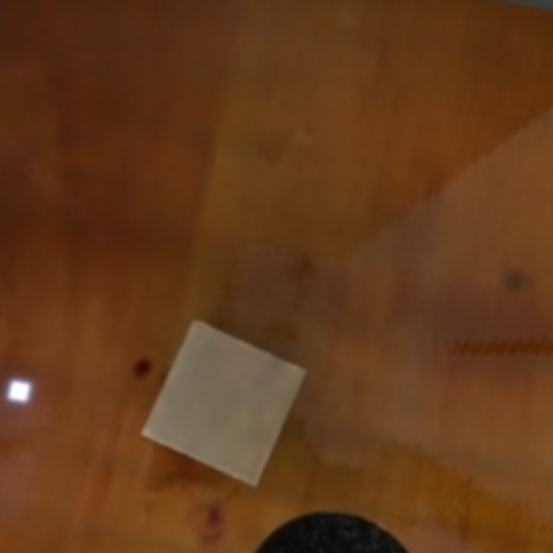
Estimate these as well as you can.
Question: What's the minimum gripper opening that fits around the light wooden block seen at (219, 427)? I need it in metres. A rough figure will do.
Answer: 0.06 m wide.

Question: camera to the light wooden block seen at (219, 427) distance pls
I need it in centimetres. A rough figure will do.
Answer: I'd say 23 cm.

